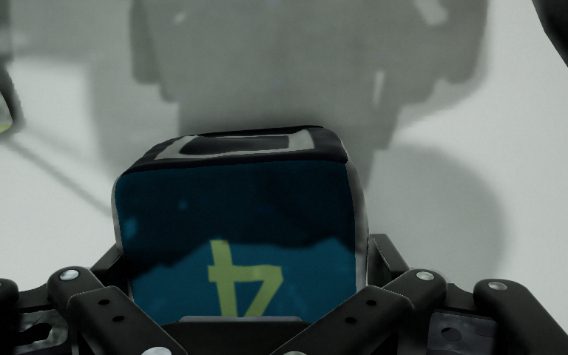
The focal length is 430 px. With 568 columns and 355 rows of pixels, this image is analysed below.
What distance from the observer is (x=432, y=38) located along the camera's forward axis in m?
0.202

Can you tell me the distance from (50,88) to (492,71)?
0.690 ft

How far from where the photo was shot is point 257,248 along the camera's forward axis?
0.138m

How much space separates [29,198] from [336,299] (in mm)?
168

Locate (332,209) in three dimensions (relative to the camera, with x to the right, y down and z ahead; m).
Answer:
(0.015, 0.010, 0.135)

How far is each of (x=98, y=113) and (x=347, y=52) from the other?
0.403 ft

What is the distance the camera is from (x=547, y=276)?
230mm

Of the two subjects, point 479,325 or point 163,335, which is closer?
point 163,335

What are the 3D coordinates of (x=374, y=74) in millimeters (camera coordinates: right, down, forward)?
(43, -49, 206)

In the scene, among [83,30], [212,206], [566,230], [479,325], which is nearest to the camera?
[479,325]

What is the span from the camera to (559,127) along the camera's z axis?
8.34 inches

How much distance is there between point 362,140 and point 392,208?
1.53 inches

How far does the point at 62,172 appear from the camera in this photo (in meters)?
0.218

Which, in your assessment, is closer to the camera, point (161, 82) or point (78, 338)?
point (78, 338)

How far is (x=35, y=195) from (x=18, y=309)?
122mm

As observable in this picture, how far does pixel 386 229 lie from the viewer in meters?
0.224

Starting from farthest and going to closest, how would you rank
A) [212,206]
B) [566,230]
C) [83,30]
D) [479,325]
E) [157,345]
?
[566,230] → [83,30] → [212,206] → [479,325] → [157,345]

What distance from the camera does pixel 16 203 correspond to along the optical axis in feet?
0.726

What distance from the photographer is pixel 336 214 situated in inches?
5.34

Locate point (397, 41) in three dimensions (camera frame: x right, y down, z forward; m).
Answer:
(0.053, -0.063, 0.203)

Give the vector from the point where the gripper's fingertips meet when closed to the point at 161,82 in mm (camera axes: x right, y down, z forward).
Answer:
(-48, -72, 26)

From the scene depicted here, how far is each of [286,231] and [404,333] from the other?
48 mm

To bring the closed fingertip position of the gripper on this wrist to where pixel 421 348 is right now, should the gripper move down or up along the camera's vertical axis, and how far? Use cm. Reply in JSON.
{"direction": "down", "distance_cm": 1.8}

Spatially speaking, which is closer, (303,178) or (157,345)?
(157,345)

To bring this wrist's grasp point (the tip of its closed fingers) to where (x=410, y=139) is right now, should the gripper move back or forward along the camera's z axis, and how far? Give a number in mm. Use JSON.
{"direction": "forward", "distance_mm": 32}

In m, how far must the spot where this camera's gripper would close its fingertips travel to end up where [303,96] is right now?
0.074

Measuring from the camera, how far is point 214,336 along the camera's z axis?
0.098 m
